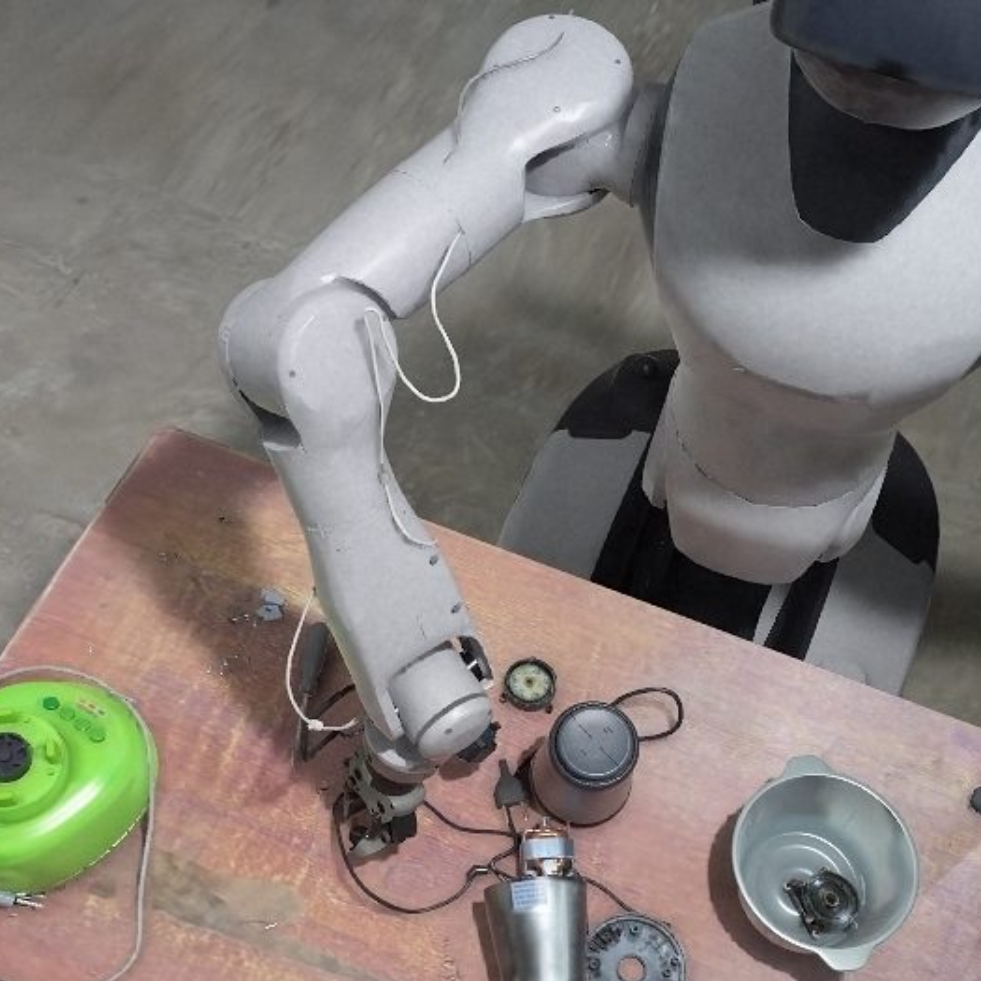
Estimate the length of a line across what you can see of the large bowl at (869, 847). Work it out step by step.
Real span ≈ 17.9 cm
Edges: (738, 817), (909, 913)
Span in pixels = √((909 - 738)² + (913 - 817)²) = 196 px
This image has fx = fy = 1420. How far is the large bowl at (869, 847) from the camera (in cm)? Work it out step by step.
Depth = focal length × real span / span in pixels = 1420 × 17.9 / 196 = 129.7 cm
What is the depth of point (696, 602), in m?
2.011
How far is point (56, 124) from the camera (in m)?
2.740
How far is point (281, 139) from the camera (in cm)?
277.1
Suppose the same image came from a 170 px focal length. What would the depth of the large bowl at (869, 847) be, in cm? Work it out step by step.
Depth = focal length × real span / span in pixels = 170 × 17.9 / 196 = 15.5 cm
